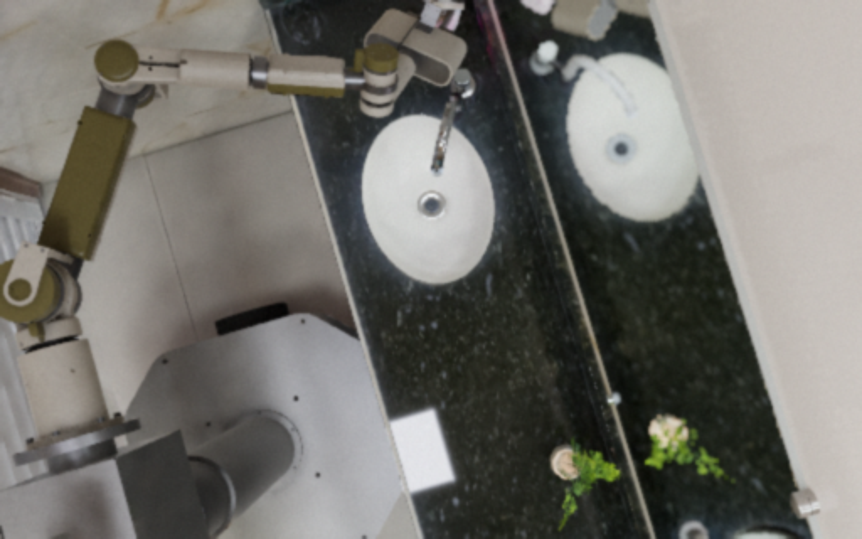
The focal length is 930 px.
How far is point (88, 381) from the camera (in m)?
1.247
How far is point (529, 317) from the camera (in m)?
1.754
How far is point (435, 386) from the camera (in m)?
1.755
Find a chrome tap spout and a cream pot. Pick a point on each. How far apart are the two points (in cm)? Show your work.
Chrome tap spout: at (448, 118), depth ≈ 155.4 cm
Cream pot: at (561, 458), depth ≈ 170.2 cm
Gap in the image plane ≈ 63.7 cm
Depth gap = 170.2 − 155.4 = 14.8 cm
Straight-line distance = √(gap in the image plane² + depth gap²) = √(63.7² + 14.8²) = 65.4 cm
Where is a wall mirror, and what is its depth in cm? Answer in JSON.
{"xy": [595, 112], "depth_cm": 102.9}
